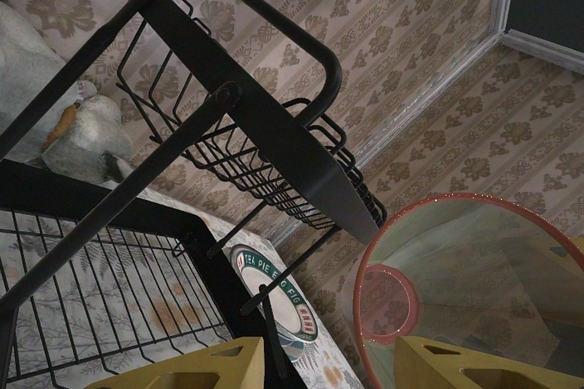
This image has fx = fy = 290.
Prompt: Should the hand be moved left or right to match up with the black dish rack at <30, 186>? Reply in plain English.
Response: With the gripper as reference, the black dish rack at <30, 186> sits to the left.

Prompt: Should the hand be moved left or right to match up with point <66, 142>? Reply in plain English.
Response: With the gripper as reference, point <66, 142> sits to the left.

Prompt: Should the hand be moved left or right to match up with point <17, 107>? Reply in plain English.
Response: With the gripper as reference, point <17, 107> sits to the left.

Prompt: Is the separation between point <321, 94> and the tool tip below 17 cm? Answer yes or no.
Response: yes

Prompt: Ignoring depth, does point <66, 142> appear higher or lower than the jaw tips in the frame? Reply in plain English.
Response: In the frame, point <66, 142> appears higher than the jaw tips.

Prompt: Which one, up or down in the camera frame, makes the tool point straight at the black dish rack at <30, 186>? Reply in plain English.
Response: For pointing at the black dish rack at <30, 186>, the required shift in the wrist image is up.

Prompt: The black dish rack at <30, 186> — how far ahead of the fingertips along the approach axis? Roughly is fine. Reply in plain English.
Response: Along the gripper's pointing direction, the black dish rack at <30, 186> lies ahead of the fingertips by 18 cm.

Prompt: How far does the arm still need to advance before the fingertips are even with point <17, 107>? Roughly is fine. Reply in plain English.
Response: The remaining forward travel before the fingers are even with point <17, 107> is 24 cm.

